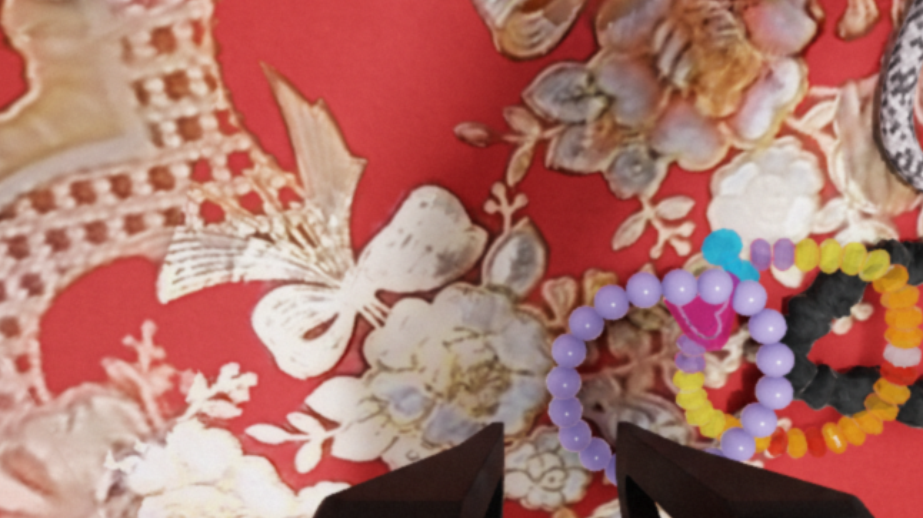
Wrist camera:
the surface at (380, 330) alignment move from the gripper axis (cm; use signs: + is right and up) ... -4.9, +1.9
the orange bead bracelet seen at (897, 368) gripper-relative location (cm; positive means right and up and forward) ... +9.0, +1.4, +1.6
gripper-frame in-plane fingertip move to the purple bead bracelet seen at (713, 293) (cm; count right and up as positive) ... +4.1, +3.3
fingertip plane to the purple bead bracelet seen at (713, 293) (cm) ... 2.0
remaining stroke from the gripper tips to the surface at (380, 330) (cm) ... 3.1
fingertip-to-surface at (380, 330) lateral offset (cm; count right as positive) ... -4.9
